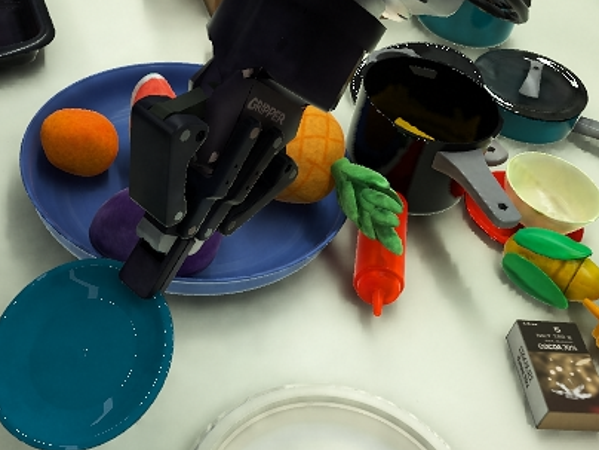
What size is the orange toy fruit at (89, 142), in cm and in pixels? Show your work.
Actual size ≈ 5.6 cm
Edges: (41, 142), (118, 142)
Size in pixels = 118 − 41 = 77 px
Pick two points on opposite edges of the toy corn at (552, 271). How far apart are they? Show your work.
Actual size ≈ 5.1 cm
Edges: (539, 299), (570, 237)
Size in pixels = √((570 − 539)² + (299 − 237)²) = 69 px
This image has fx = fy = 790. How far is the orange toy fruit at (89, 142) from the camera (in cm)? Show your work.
Distance = focal length × actual size ÷ size in pixels = 790 × 5.6 ÷ 77 = 57.5 cm
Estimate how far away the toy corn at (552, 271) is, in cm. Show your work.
Distance = focal length × actual size ÷ size in pixels = 790 × 5.1 ÷ 69 = 58.4 cm
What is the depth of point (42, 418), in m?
0.385
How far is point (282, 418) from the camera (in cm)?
47.2
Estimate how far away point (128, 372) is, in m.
0.389
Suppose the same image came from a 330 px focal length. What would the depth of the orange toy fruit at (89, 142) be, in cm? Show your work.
Distance = focal length × actual size ÷ size in pixels = 330 × 5.6 ÷ 77 = 24.0 cm
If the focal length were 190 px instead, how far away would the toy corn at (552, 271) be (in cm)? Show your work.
Distance = focal length × actual size ÷ size in pixels = 190 × 5.1 ÷ 69 = 14.0 cm
